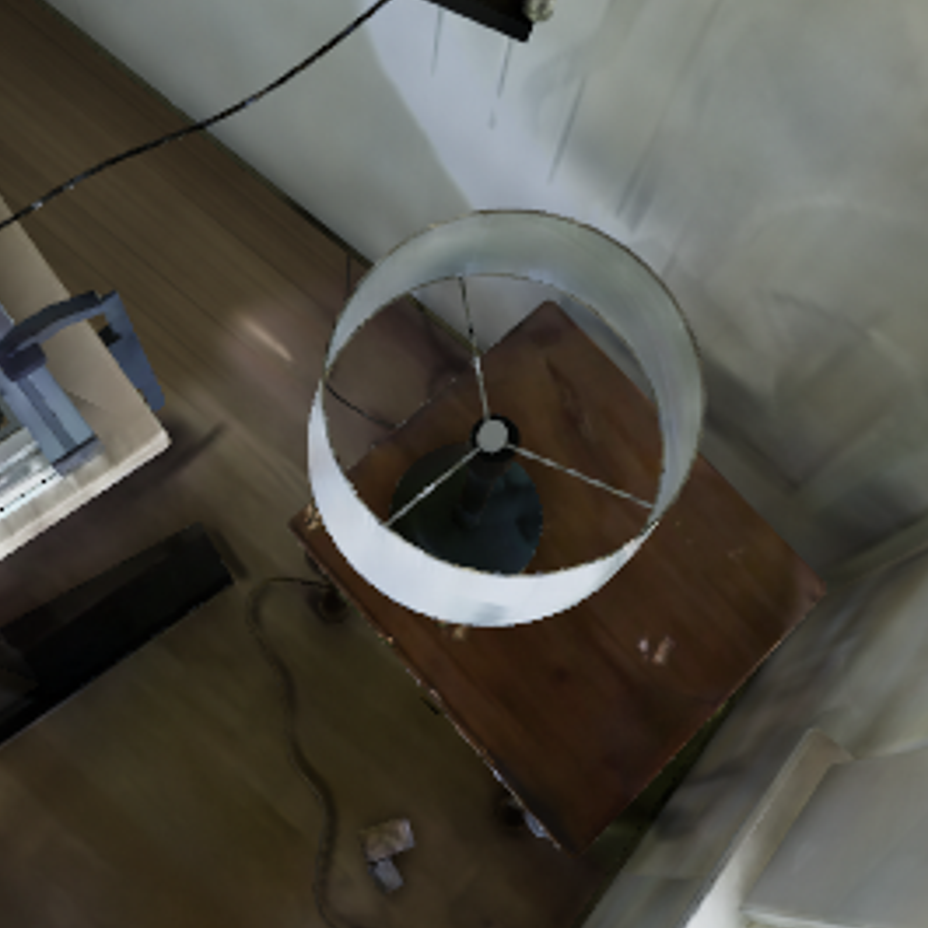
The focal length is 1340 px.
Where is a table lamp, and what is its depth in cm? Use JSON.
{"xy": [449, 555], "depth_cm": 128.4}
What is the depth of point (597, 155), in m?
1.306
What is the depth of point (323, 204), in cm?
192.8
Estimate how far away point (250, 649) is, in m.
1.748
